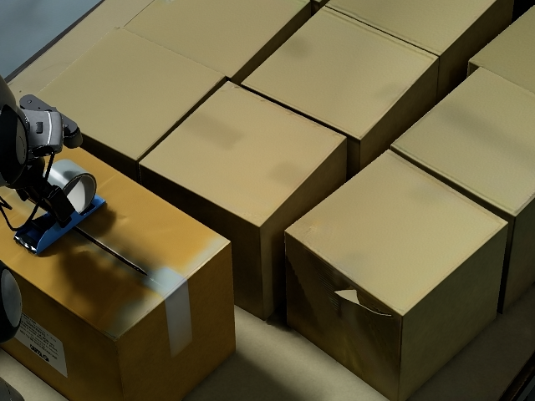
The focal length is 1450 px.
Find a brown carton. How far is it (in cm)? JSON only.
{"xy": [419, 259], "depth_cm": 228.7}
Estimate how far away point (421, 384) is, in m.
2.417
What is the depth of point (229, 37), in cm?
266.7
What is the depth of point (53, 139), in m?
2.101
